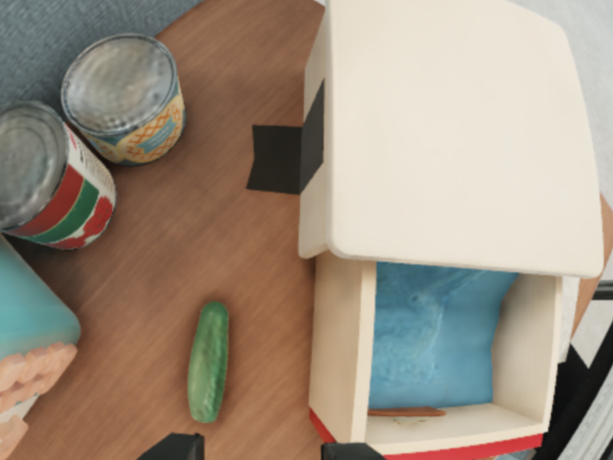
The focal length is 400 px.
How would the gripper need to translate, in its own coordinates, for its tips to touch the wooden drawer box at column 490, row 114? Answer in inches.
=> Right 4.0 in; up 5.2 in; forward 1.1 in
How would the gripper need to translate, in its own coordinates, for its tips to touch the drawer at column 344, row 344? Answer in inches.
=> Right 1.4 in; up 1.2 in; forward 1.8 in
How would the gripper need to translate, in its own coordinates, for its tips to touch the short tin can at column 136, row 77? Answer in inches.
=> Left 2.6 in; up 6.4 in; forward 2.8 in
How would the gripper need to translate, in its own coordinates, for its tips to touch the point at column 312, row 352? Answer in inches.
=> Right 1.2 in; up 0.3 in; forward 4.2 in
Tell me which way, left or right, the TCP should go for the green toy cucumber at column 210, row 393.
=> Left
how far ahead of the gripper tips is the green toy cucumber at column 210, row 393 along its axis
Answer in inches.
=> ~3.3 in
